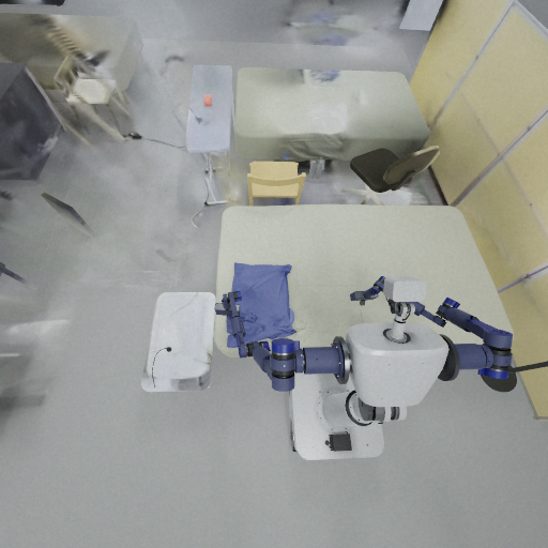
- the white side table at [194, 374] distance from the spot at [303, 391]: 0.72 m.
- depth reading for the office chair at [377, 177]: 2.60 m.
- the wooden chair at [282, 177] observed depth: 2.57 m.
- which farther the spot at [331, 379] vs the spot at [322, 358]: The spot at [331, 379].
